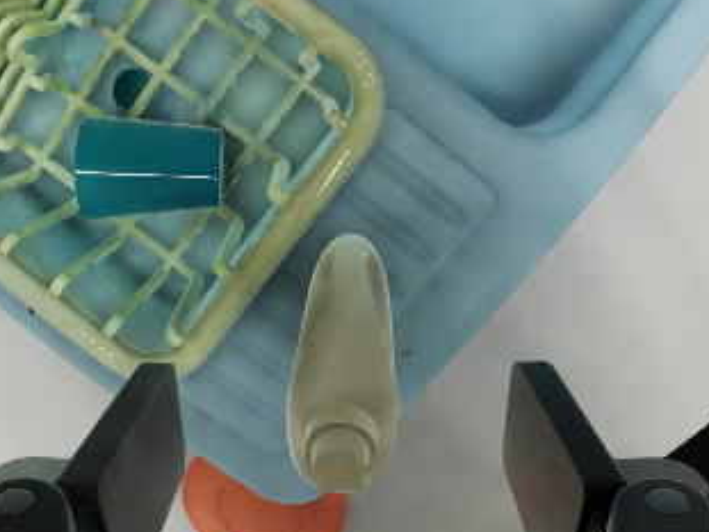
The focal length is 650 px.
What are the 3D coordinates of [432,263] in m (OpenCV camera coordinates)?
(0.025, -0.001, 0.211)

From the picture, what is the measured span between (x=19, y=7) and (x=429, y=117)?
0.164 m

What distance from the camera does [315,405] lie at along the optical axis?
0.145m

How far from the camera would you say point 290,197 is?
20.3cm

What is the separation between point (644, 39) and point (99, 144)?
19.5 centimetres

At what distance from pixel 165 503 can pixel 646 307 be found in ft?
0.964

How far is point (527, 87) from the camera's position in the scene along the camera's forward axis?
25.2 cm

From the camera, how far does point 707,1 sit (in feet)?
0.614

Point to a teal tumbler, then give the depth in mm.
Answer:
(178, 165), 225 mm

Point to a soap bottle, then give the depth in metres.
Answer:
(356, 373), 0.147 metres

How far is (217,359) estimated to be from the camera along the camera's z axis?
0.728 feet

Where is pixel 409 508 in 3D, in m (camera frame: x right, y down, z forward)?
(0.032, 0.140, 0.358)

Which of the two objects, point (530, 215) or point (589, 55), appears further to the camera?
point (589, 55)

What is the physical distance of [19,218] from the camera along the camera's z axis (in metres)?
0.246

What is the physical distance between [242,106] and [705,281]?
25.6 centimetres

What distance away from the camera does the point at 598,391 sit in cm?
33.6

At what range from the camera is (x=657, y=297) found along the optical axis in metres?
0.320

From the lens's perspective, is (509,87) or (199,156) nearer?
(199,156)
